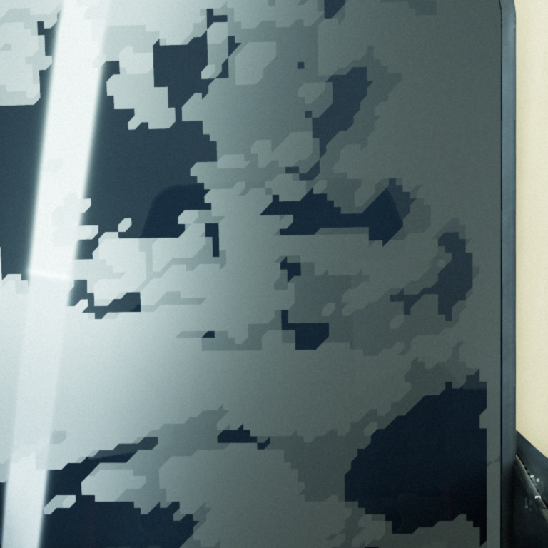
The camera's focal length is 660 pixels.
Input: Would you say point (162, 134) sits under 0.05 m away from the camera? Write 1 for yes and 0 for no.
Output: 0
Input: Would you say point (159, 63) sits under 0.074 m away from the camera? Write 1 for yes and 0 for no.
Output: 0
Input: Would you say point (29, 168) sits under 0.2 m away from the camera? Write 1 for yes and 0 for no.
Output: 1
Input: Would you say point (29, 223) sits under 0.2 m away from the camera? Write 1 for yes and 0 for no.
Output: 1
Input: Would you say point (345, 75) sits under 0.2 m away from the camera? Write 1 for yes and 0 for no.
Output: 1
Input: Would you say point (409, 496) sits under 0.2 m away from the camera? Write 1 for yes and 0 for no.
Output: 1
